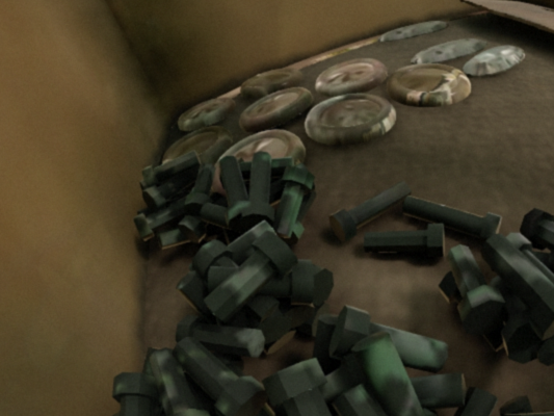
**Question:** So how far is the surface at (x=181, y=60) from the round disc @ (x=347, y=75), in centimetres? No need to be exact. Number only.
**Answer:** 12

**Question:** Which object, the round disc @ (x=347, y=75) or the surface at (x=396, y=243), has more distance to the camera?
**Answer:** round disc @ (x=347, y=75)

**Question:** Is the surface at (x=450, y=359) set back farther from the camera than the surface at (x=181, y=60)?
**Answer:** nope

**Question:** I need to know which of the surface at (x=47, y=155) and the surface at (x=193, y=112) is farther from the camera.
**Answer:** surface at (x=193, y=112)

**Question:** Depth to the surface at (x=411, y=264), please. Answer in centimetres. No need to be exact. Number only.
**Answer:** 8

**Question:** How far is the surface at (x=450, y=359) to the surface at (x=396, y=243), in centimetres? No need to be exact. Number only.
**Answer:** 3

**Question:** What is the depth value of the surface at (x=553, y=43), in centimetres? No need to be exact. Number only.
**Answer:** 16

**Question:** how far between the surface at (x=553, y=43) and the surface at (x=47, y=155)
Answer in centimetres. No need to be exact. Number only.
**Answer:** 29

